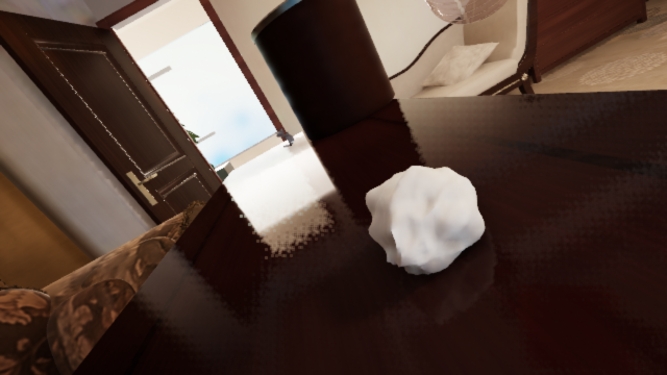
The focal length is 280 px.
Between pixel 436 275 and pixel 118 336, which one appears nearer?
pixel 436 275

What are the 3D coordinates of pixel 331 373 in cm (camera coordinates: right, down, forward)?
(-0.1, 7.5, 11.3)

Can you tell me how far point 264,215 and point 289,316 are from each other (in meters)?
0.19

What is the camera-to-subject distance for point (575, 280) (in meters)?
0.10

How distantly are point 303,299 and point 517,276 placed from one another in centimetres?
10.8

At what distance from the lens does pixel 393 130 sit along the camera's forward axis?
0.38 m

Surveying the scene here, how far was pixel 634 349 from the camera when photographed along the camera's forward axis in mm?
76

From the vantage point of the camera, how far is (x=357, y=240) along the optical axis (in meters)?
0.19

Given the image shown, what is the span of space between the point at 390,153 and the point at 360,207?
102 millimetres

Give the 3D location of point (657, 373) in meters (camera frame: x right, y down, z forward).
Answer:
(0.081, 0.047, 0.070)

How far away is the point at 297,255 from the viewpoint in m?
0.21

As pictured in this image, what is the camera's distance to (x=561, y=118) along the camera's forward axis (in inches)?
7.71

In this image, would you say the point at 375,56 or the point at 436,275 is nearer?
the point at 436,275

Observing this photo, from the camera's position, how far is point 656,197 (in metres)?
0.11

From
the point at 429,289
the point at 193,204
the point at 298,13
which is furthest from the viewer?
the point at 193,204

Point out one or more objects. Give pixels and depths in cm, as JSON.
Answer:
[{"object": "black trash bin", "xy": [320, 85], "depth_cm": 52.3}, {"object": "crumpled white paper", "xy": [422, 222], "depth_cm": 12.1}]

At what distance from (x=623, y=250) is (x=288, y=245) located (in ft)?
0.64

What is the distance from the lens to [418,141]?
296 millimetres
